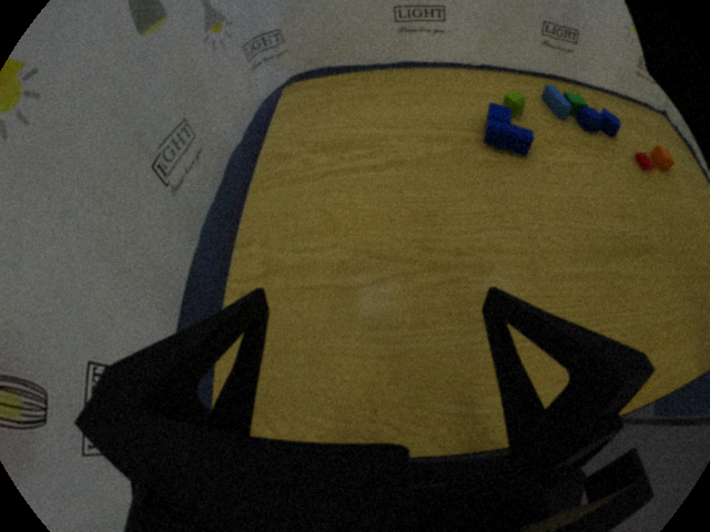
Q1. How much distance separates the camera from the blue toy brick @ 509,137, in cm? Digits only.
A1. 29.7

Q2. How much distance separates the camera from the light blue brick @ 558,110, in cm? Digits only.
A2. 32.7

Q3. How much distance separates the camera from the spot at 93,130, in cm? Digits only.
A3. 14.2

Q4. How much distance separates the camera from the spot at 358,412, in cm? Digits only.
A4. 22.6

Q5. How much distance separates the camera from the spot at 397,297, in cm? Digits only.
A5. 26.5

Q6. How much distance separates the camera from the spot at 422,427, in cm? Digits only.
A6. 21.3

